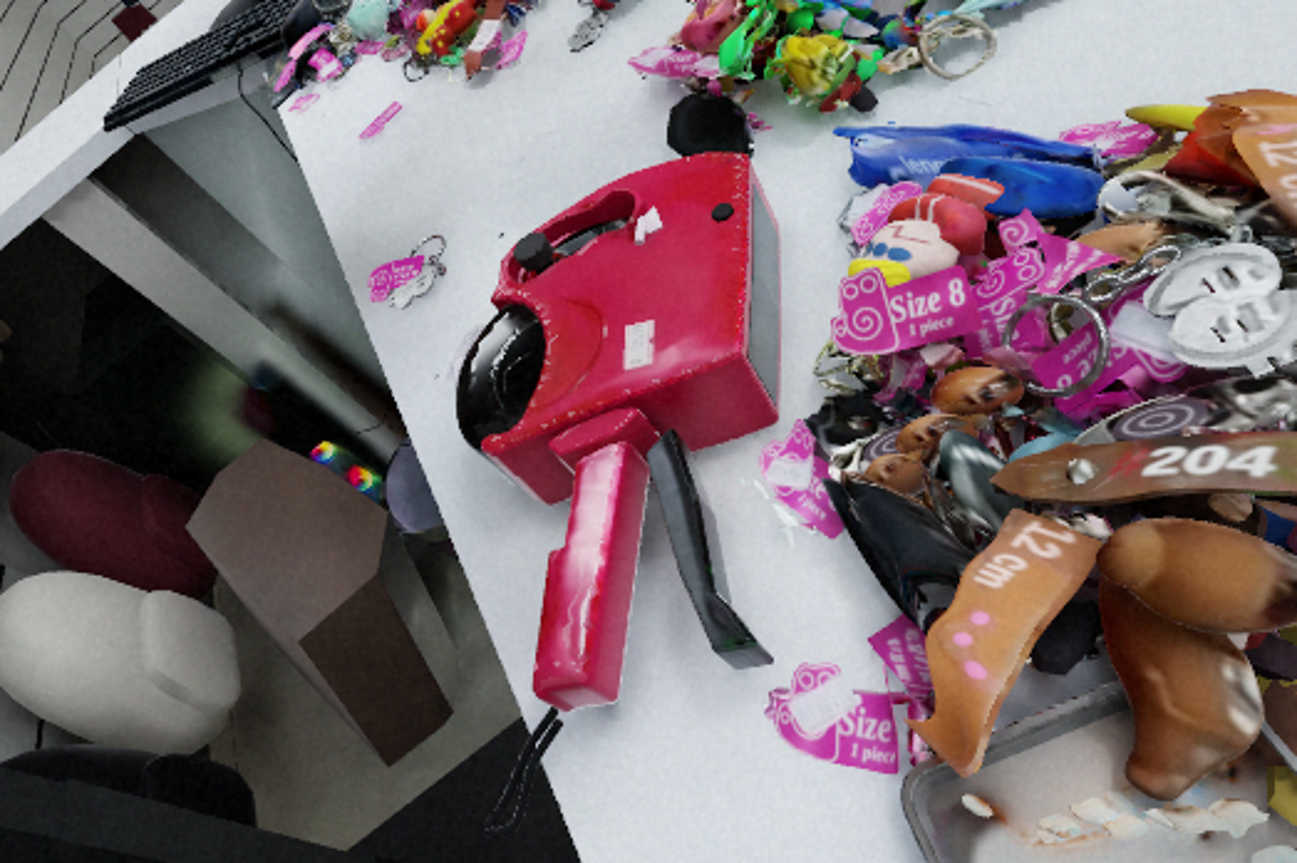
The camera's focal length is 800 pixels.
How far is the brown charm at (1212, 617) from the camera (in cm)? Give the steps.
Real size ≈ 5.5 cm
Opposite edges: (1198, 521), (1234, 758)
Size in the image = √((1234 - 1198)² + (758 - 521)²) = 240 px
Distance from the camera = focal length × real size / size in the image = 800 × 5.5 / 240 = 18.3 cm
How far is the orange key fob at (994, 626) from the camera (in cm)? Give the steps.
Real size ≈ 6.9 cm
Opposite edges: (927, 746), (1054, 521)
Size in the image = √((1054 - 927)² + (746 - 521)²) = 258 px
Distance from the camera = focal length × real size / size in the image = 800 × 6.9 / 258 = 21.4 cm
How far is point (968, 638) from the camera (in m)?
0.206
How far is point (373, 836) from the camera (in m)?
1.208
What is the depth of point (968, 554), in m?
0.225
